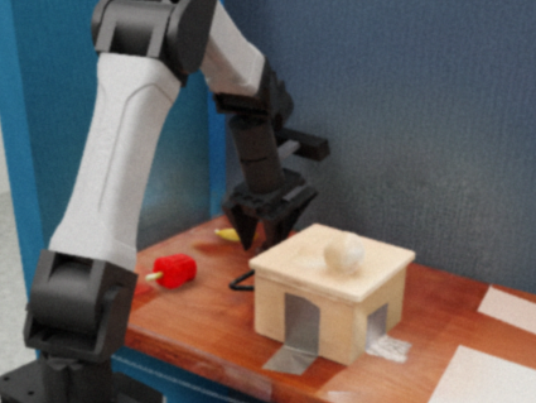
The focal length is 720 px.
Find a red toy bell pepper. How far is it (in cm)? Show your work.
Location: (174, 274)
Edges: (145, 276), (196, 267)
Size in the image = √((196 − 145)² + (276 − 267)²) = 52 px
Actual size ≈ 7.3 cm
Distance = focal length × actual size / size in the image = 720 × 7.3 / 52 = 101.1 cm
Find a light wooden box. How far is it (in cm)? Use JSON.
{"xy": [344, 327], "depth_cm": 82.9}
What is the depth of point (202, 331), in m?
0.90
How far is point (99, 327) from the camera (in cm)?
64.2
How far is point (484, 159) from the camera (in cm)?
102.5
